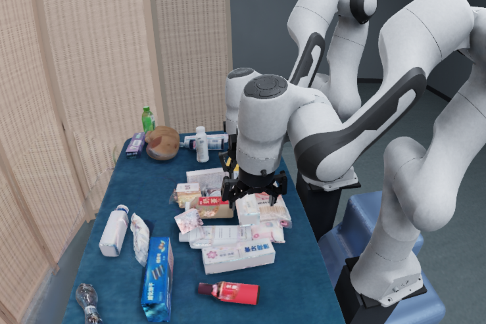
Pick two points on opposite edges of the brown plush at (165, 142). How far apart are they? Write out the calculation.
Actual size ≈ 14.2 cm
Endpoints: (147, 142), (179, 142)
Apparent size = 179 - 147 = 32 px
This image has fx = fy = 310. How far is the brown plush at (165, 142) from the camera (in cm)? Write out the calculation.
Distance = focal length * actual size / apparent size = 310 * 14.2 / 32 = 137.6 cm
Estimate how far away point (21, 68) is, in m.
1.343
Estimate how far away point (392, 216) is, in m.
0.599
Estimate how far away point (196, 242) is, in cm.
87.6
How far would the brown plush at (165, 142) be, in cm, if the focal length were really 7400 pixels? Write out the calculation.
Distance = focal length * actual size / apparent size = 7400 * 14.2 / 32 = 3283.8 cm
